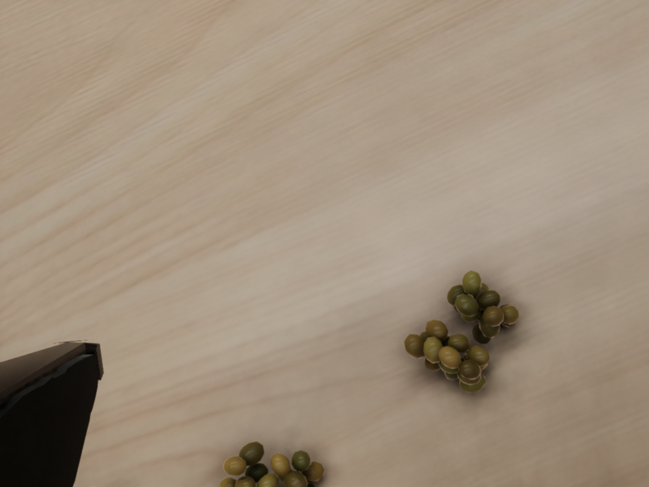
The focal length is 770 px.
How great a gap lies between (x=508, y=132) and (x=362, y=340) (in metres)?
0.06

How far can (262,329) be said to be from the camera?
17.4 cm

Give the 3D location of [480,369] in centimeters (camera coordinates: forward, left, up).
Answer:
(14.7, -3.0, -2.4)

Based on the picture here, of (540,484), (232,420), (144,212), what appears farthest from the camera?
(144,212)

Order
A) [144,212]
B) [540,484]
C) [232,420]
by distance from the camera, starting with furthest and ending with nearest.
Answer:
1. [144,212]
2. [232,420]
3. [540,484]

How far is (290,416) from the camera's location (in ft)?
0.54

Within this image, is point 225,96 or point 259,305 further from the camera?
point 225,96

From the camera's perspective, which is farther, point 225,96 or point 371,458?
point 225,96

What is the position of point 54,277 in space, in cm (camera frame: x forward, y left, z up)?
(19.6, 6.9, -0.9)

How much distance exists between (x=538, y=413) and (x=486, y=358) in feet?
0.05

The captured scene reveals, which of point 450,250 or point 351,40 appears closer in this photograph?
point 450,250

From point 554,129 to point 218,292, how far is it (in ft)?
0.28

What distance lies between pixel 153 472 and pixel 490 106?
0.11 m

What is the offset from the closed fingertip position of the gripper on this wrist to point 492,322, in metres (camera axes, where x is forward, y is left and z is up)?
(0.041, -0.022, 0.001)

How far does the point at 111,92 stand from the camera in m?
0.22

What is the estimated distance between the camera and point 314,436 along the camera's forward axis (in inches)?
6.31

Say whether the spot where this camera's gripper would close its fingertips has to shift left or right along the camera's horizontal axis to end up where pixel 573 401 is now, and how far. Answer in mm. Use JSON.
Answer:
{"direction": "right", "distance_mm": 38}

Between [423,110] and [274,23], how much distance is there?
54 millimetres

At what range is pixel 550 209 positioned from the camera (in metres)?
0.17

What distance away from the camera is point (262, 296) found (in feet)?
0.58

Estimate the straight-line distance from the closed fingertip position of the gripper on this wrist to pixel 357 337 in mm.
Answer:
59

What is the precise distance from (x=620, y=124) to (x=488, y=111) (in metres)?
0.03

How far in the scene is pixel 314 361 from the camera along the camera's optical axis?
16.7cm

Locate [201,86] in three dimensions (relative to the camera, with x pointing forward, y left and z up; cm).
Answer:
(21.0, 3.4, 4.3)

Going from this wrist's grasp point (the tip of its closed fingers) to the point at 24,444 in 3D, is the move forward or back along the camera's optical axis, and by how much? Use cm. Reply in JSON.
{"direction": "back", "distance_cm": 2.7}

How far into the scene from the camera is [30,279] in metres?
0.20

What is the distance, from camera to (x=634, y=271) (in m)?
0.16
